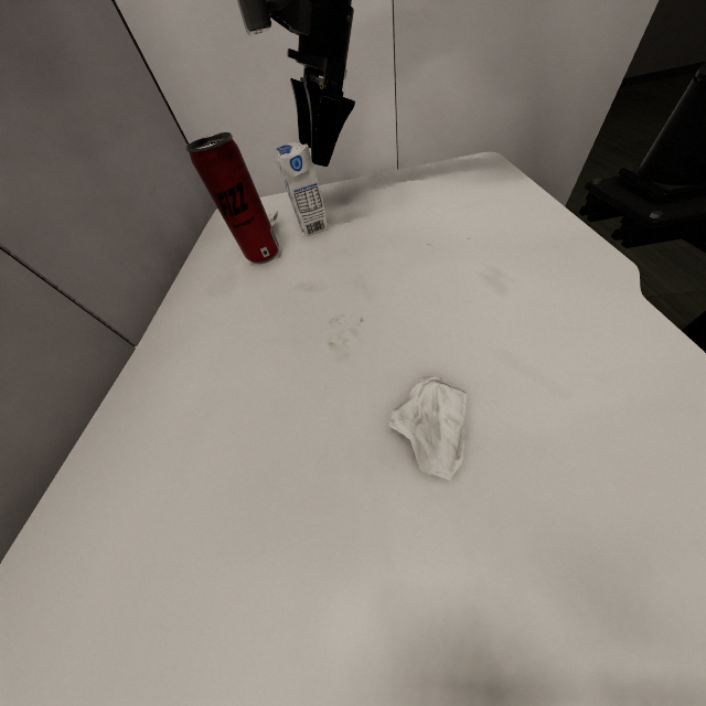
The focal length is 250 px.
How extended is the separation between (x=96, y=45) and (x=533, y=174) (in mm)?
774

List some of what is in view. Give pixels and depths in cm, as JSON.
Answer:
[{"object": "red drink can", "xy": [218, 168], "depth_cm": 28.6}]

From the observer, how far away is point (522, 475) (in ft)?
0.571

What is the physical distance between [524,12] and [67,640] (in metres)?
0.873

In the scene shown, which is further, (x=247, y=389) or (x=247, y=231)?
(x=247, y=231)

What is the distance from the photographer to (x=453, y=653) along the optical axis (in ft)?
0.435

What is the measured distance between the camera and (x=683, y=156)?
10.68 inches

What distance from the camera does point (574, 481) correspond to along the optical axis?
16.8cm

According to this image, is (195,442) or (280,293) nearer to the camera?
(195,442)

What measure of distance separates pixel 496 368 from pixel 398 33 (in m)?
0.554

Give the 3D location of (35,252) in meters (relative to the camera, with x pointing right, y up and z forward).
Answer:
(-0.291, 0.093, 0.231)

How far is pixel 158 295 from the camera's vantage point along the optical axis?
36.6 centimetres

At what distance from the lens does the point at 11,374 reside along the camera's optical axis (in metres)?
0.208

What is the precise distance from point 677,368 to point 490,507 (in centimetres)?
19.3

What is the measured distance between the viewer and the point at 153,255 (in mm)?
368

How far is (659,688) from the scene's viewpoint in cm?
11.7

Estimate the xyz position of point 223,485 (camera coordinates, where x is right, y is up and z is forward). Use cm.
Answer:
(-10.4, -10.7, 20.2)

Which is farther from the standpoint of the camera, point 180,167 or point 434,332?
point 180,167
